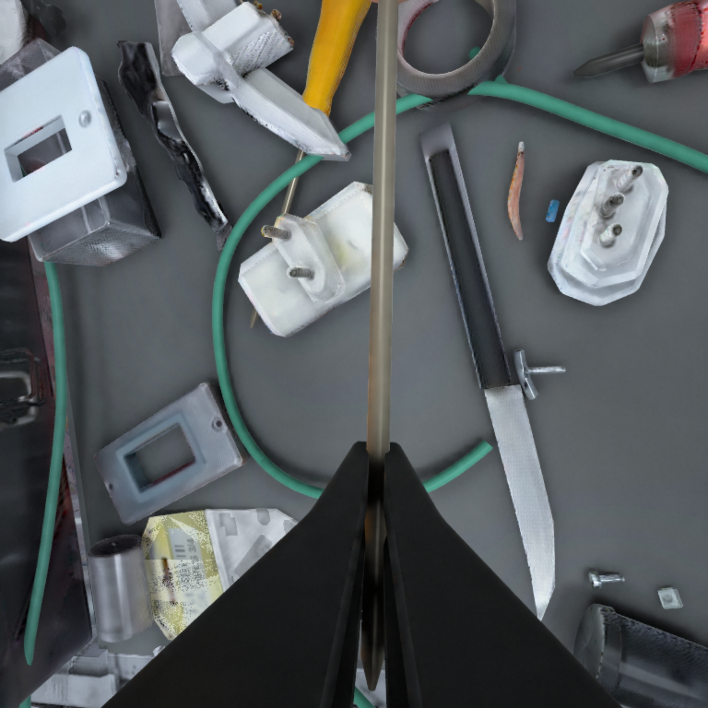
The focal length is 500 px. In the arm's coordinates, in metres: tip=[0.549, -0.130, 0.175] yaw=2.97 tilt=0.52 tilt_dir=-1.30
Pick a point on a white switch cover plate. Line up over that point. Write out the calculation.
White switch cover plate: at (33, 205)
Going straight down, the gripper lands at: (442, 388)
Gap right in the image ≈ -0.187 m
Gap up in the image ≈ 0.081 m
Image right, in the arm's axes = (cos(yaw), sin(yaw)) = (cos(2.97), sin(2.97)) = (-0.985, 0.171)
Image up, in the arm's axes = (-sin(yaw), cos(yaw)) = (-0.171, -0.985)
Move = gap right × image right + gap up × image up = -0.187 × (-0.985, 0.171) + 0.081 × (-0.171, -0.985) = (0.170, -0.112) m
New position = tip + move = (0.549, -0.130) + (0.170, -0.112) = (0.719, -0.242) m
Length of the move = √(0.170² + (-0.112)²) = 0.204 m
Already lined up (within 0.02 m)? 0.204 ≥ 0.02, so no
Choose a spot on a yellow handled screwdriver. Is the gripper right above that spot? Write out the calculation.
Yellow handled screwdriver: at (336, 29)
Going straight down, the gripper lands at: (442, 388)
Gap right in the image ≈ -0.050 m
Gap up in the image ≈ 0.157 m
Image right, in the arm's axes = (cos(yaw), sin(yaw)) = (cos(2.97), sin(2.97)) = (-0.985, 0.171)
Image up, in the arm's axes = (-sin(yaw), cos(yaw)) = (-0.171, -0.985)
Move = gap right × image right + gap up × image up = -0.050 × (-0.985, 0.171) + 0.157 × (-0.171, -0.985) = (0.022, -0.163) m
New position = tip + move = (0.549, -0.130) + (0.022, -0.163) = (0.571, -0.293) m
Length of the move = √(0.022² + (-0.163)²) = 0.164 m
Lined up (within 0.02 m)? 0.164 ≥ 0.02, so no
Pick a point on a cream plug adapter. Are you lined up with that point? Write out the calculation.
Cream plug adapter: at (324, 242)
Going straight down, the gripper lands at: (442, 388)
Gap right in the image ≈ -0.051 m
Gap up in the image ≈ 0.065 m
Image right, in the arm's axes = (cos(yaw), sin(yaw)) = (cos(2.97), sin(2.97)) = (-0.985, 0.171)
Image up, in the arm's axes = (-sin(yaw), cos(yaw)) = (-0.171, -0.985)
Move = gap right × image right + gap up × image up = -0.051 × (-0.985, 0.171) + 0.065 × (-0.171, -0.985) = (0.039, -0.073) m
New position = tip + move = (0.549, -0.130) + (0.039, -0.073) = (0.588, -0.203) m
Length of the move = √(0.039² + (-0.073)²) = 0.083 m
Lined up (within 0.02 m)? 0.083 ≥ 0.02, so no
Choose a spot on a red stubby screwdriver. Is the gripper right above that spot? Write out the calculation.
Red stubby screwdriver: at (663, 37)
Going straight down, the gripper lands at: (442, 388)
Gap right in the image ≈ 0.077 m
Gap up in the image ≈ 0.136 m
Image right, in the arm's axes = (cos(yaw), sin(yaw)) = (cos(2.97), sin(2.97)) = (-0.985, 0.171)
Image up, in the arm's axes = (-sin(yaw), cos(yaw)) = (-0.171, -0.985)
Move = gap right × image right + gap up × image up = 0.077 × (-0.985, 0.171) + 0.136 × (-0.171, -0.985) = (-0.099, -0.121) m
New position = tip + move = (0.549, -0.130) + (-0.099, -0.121) = (0.450, -0.251) m
Length of the move = √((-0.099)² + (-0.121)²) = 0.156 m
Lined up (within 0.02 m)? 0.156 ≥ 0.02, so no
